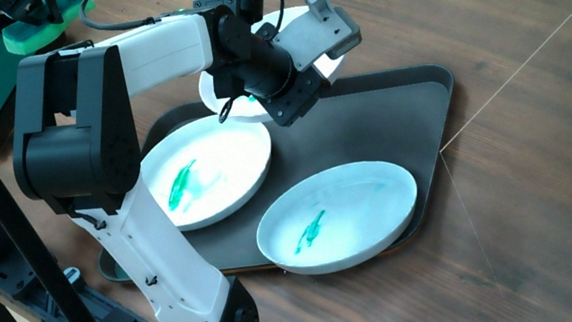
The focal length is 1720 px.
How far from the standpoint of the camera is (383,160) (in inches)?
77.14

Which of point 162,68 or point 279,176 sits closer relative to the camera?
point 162,68

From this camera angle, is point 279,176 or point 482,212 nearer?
point 482,212

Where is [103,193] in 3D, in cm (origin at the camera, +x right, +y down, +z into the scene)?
(-15.5, 2.7, 146.0)

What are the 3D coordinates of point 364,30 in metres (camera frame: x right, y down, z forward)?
(0.098, -0.163, 2.157)

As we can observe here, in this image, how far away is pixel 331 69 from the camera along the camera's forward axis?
1937mm

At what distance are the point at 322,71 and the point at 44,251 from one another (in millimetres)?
390

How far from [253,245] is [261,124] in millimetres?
178

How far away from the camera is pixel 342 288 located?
6.041ft

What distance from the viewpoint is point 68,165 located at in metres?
1.452

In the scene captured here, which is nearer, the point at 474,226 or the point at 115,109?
the point at 115,109

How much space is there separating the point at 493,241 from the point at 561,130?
16.6cm

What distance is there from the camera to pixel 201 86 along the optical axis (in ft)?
6.501

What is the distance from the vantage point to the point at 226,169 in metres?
2.052

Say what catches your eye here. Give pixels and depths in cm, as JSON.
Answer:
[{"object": "plate", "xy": [306, 219], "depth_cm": 191.9}]

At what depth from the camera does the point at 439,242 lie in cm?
183.1

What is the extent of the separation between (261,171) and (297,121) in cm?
9.1

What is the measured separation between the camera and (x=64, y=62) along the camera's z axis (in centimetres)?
149.8
